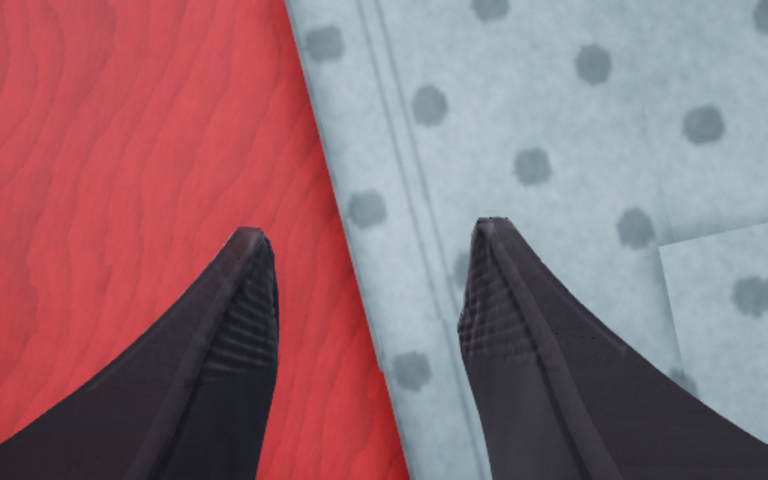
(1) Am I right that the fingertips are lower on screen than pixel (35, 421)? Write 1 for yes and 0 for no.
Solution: 0
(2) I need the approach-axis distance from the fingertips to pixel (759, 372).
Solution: 1.7cm
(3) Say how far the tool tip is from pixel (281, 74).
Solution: 6.6cm
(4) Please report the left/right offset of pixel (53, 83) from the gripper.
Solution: 7.0cm to the left
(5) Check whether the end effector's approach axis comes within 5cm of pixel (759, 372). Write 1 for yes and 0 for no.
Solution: 0
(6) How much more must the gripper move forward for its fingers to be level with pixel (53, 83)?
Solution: 5.9cm
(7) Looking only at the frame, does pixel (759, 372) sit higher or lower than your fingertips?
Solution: lower
